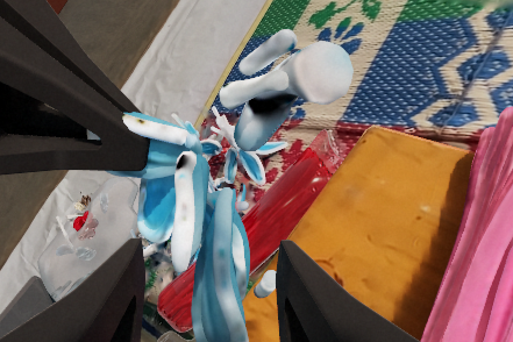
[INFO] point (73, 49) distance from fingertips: 8.4 cm.
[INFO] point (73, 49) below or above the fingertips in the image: Above.
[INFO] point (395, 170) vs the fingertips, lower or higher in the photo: Higher.
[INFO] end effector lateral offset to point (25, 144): Left by 6.7 cm.
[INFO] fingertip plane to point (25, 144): 5.7 cm.
